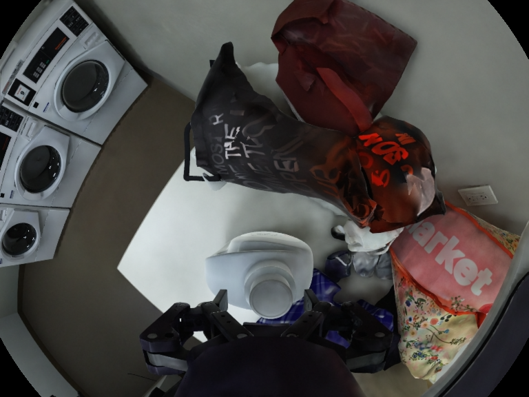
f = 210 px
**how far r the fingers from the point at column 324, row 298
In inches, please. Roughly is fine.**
10 inches.

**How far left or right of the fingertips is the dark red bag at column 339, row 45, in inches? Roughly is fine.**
5 inches right.

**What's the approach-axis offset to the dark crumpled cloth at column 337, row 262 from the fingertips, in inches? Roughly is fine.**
10 inches.

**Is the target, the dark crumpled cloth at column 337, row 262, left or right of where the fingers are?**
Right.

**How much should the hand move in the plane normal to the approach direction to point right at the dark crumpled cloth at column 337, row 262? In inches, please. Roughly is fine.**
7 inches right, 1 inch down.

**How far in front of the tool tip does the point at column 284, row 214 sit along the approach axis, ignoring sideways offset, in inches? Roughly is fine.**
11 inches.

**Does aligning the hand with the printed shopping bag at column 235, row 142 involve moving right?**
No.

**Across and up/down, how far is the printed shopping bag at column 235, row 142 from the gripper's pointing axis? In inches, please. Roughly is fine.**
The gripper should go 2 inches left and 7 inches up.

